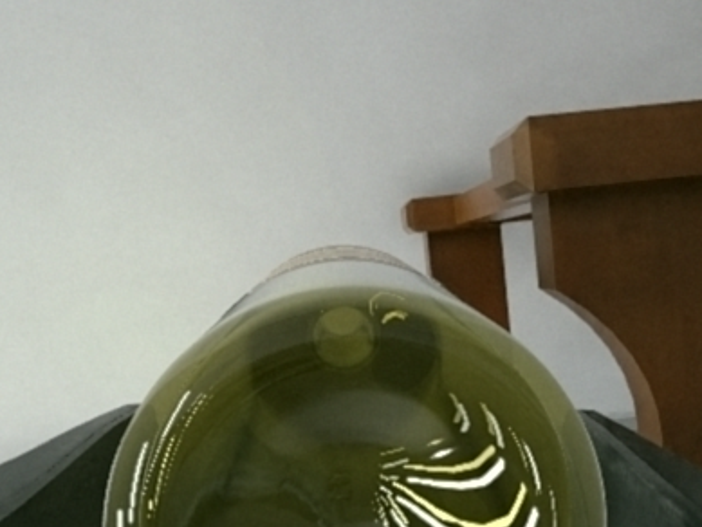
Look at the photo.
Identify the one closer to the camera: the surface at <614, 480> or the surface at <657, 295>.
The surface at <614, 480>.

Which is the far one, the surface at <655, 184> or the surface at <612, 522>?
The surface at <655, 184>.

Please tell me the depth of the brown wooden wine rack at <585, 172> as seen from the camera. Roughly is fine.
17cm.

